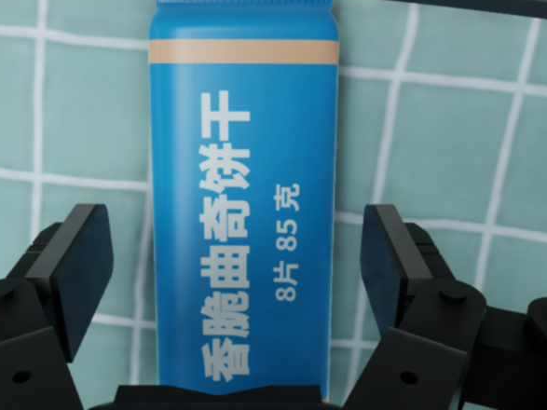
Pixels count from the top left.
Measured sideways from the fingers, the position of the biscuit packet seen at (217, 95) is 5 mm left.
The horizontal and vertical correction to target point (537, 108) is 97 mm right and 23 mm up.
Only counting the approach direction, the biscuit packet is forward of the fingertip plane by 13 mm.
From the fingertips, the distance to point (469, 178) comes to 86 mm.
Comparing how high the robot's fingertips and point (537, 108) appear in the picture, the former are lower.
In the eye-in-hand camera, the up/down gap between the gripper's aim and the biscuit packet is 35 mm up.
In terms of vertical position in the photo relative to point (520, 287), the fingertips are further up.
